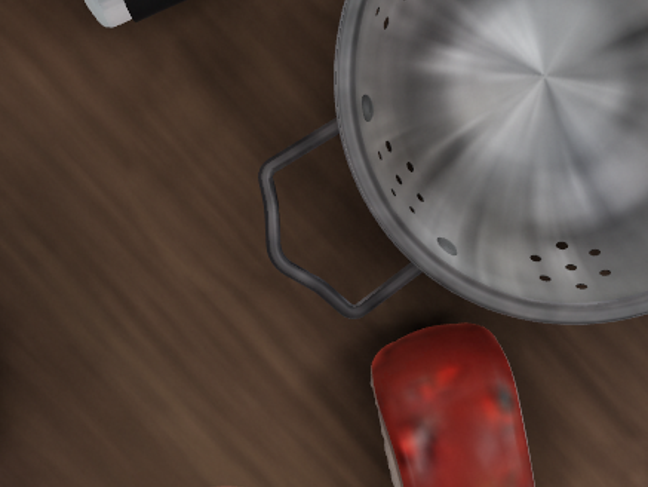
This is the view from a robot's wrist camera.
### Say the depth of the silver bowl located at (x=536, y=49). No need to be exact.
0.23 m.

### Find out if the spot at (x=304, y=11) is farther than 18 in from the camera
No.

